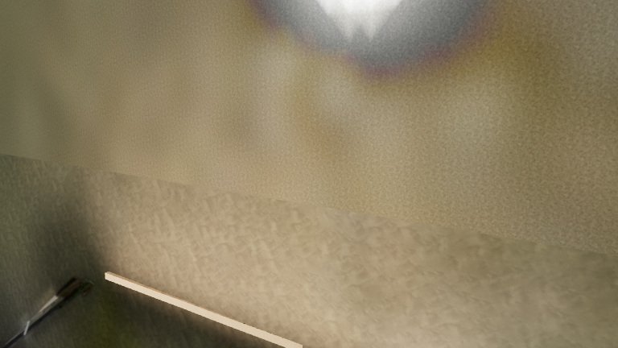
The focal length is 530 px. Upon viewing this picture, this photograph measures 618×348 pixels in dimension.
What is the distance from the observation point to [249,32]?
3.408 feet

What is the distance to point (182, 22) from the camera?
1162 mm

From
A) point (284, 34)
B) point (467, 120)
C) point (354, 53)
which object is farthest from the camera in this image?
point (284, 34)

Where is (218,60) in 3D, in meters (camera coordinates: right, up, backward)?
(-0.187, 0.234, -1.103)

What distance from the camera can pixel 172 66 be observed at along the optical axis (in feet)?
3.936

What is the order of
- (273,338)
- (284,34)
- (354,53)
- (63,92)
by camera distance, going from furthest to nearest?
1. (63,92)
2. (273,338)
3. (284,34)
4. (354,53)

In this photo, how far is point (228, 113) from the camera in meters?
1.100

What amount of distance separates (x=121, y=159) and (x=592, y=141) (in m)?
1.088

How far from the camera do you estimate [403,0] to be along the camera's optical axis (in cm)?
82.6

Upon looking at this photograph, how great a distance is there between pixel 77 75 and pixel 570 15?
1245 mm

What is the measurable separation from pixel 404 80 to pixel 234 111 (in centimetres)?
39.2

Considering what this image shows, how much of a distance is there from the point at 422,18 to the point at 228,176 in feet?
1.716

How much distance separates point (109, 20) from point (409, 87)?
0.865 meters

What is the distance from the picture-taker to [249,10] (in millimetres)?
1034

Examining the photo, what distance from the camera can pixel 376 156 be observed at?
0.887 metres

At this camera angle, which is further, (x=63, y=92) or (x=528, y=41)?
(x=63, y=92)

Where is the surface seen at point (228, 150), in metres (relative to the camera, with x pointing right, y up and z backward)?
(-0.169, 0.050, -1.114)

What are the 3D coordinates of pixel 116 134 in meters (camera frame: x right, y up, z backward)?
(-0.496, 0.100, -1.374)

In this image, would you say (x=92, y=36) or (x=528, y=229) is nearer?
(x=528, y=229)

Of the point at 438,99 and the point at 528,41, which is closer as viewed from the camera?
the point at 528,41

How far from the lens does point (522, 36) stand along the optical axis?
0.721 meters

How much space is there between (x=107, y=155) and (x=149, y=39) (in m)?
0.352

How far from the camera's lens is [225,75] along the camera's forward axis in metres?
1.094
